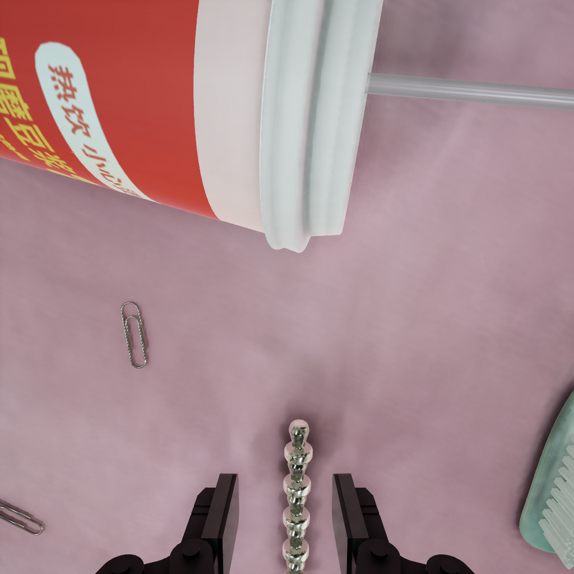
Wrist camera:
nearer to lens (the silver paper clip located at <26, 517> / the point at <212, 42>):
point at <212, 42>
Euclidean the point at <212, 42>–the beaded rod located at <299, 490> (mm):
162
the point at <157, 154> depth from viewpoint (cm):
9.6
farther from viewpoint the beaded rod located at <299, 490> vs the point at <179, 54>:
beaded rod located at <299, 490>
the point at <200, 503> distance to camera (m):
0.155
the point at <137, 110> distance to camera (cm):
9.0
